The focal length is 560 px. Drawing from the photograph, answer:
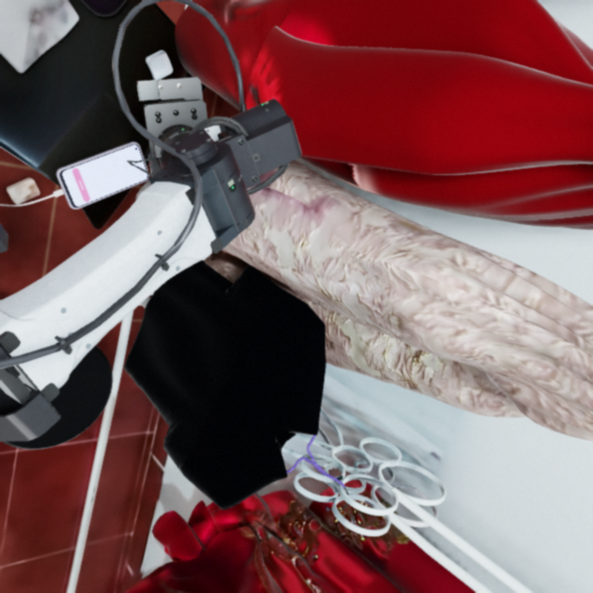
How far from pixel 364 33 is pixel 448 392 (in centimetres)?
49.8

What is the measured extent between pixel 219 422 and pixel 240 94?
1.860 feet

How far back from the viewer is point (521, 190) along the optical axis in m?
0.583

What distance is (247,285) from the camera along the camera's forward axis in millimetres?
942

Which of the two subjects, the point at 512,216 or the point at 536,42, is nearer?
the point at 536,42

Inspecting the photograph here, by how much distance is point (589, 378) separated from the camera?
1.781ft

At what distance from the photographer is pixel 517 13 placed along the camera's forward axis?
1.773ft

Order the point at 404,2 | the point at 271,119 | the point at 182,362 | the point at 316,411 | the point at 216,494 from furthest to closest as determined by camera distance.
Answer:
the point at 182,362, the point at 216,494, the point at 316,411, the point at 404,2, the point at 271,119

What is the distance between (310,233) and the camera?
74.2cm

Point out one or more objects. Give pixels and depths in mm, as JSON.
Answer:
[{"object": "white charger plug", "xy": [31, 189], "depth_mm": 1367}, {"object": "smartphone", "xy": [95, 181], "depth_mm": 1035}, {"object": "black garment", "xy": [248, 382], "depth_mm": 933}, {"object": "white rack", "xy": [400, 523], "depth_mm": 866}]

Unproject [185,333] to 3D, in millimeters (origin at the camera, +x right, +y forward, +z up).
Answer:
(-211, 1073, -70)

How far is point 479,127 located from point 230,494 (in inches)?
28.50

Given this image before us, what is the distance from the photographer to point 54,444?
1160mm

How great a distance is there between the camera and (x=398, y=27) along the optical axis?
24.88 inches

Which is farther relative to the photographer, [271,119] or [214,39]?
[214,39]

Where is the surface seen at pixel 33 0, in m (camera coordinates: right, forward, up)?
(-0.407, 0.874, 0.458)

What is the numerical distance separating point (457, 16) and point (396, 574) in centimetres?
88.9

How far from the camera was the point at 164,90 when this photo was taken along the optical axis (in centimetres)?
60.7
